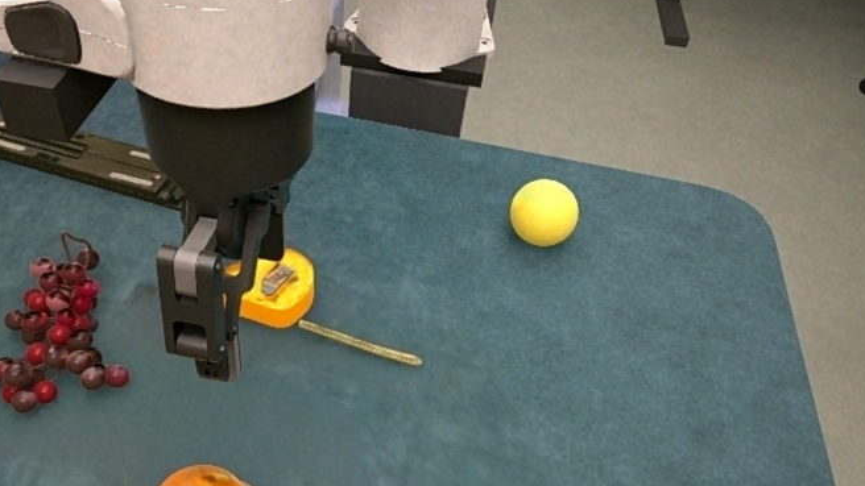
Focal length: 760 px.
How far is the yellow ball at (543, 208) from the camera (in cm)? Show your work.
Actual size ~ 6.0 cm
Endpoints: (543, 179), (543, 246)
Size in the image = 246 - 179 = 67 px
Distance from the camera = focal length * actual size / size in the image = 760 * 6.0 / 67 = 68.1 cm
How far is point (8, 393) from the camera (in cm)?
54.4
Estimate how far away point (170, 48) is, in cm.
26.7
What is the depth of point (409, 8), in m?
0.851
